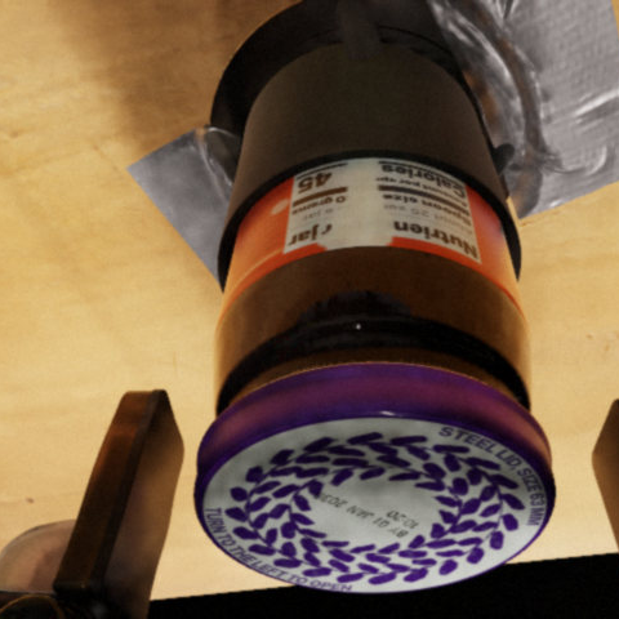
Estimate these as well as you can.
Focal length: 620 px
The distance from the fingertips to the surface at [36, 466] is 293 millimetres.
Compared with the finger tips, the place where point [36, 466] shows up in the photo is lower.
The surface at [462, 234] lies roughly 33 millimetres from the fingertips.
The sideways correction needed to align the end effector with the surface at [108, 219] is 101 millimetres left.
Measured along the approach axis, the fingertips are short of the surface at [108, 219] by 104 millimetres.
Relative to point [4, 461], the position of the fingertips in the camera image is higher.
